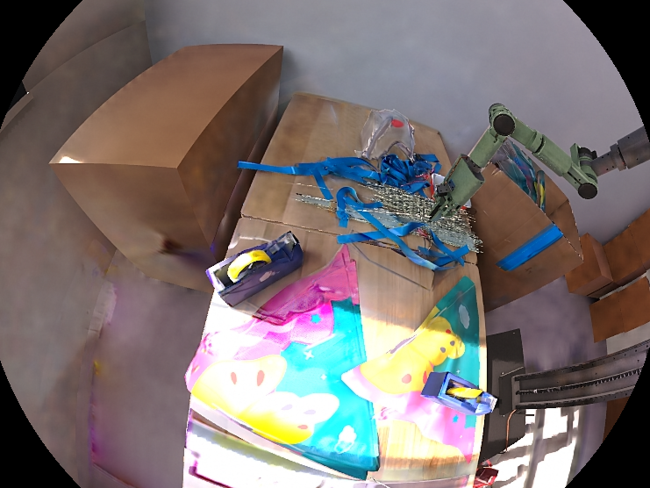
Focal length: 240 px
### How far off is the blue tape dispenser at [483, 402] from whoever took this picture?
38.9 centimetres

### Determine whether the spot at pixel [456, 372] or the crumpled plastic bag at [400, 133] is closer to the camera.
the spot at pixel [456, 372]

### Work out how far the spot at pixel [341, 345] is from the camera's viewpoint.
49.6 centimetres

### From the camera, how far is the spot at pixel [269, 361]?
45.1 centimetres

